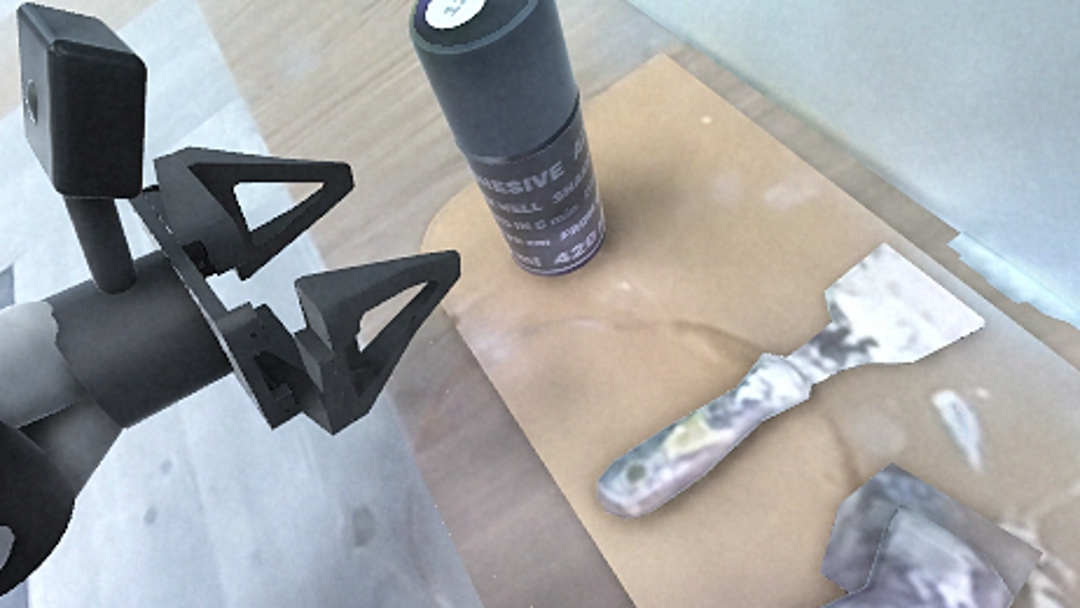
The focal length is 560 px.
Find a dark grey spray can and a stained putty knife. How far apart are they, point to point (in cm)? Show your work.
Dark grey spray can: at (538, 181), depth ≈ 27.7 cm
Stained putty knife: at (884, 323), depth ≈ 27.6 cm
Offset across the image ≈ 18.4 cm
Depth offset = 27.7 − 27.6 = 0.1 cm
Straight-line distance = √(offset across the image² + depth offset²) = √(18.4² + 0.1²) = 18.4 cm
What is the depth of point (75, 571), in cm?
39.7
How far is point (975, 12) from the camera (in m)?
0.22
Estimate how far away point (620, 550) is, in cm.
27.9
